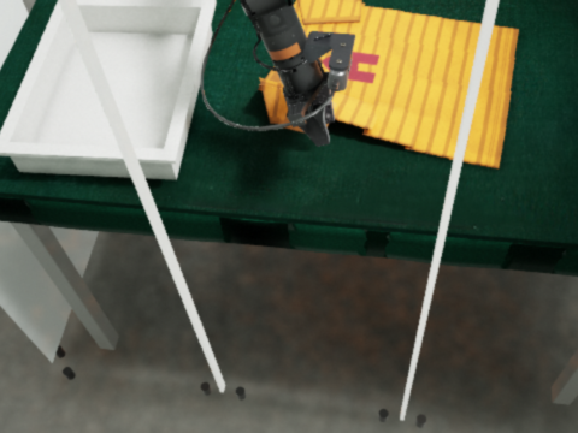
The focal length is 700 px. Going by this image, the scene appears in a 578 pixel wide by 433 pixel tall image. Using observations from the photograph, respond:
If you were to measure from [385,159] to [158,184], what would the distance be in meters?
0.364

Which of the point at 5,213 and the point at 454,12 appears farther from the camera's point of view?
the point at 454,12

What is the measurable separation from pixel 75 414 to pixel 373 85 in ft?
3.532

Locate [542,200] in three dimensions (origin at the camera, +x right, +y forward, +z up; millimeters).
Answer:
(379, 1055, 24)

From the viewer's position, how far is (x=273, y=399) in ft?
5.497

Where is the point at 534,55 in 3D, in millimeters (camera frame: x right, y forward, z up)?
(424, 1221, 278)

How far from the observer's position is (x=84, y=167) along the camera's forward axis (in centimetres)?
111.9

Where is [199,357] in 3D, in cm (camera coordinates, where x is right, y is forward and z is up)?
(-22.3, 174.7, -35.2)

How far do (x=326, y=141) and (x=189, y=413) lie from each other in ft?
2.982

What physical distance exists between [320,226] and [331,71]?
262mm

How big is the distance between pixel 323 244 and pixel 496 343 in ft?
2.631

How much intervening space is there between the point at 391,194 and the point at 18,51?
75.7 cm

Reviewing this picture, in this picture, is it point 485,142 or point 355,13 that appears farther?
point 355,13

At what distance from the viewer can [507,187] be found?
1.072 m

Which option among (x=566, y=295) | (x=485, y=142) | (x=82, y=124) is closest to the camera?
(x=485, y=142)

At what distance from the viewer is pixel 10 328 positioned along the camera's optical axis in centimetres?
182.5

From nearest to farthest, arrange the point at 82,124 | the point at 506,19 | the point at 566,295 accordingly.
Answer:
the point at 82,124 → the point at 506,19 → the point at 566,295

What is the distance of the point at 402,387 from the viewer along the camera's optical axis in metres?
1.672

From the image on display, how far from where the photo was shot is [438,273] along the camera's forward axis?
1836 millimetres

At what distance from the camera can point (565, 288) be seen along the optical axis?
5.874 ft

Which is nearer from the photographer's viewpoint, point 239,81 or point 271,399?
point 239,81

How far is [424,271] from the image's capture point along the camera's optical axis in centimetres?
184.3

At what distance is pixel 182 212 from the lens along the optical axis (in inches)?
43.16
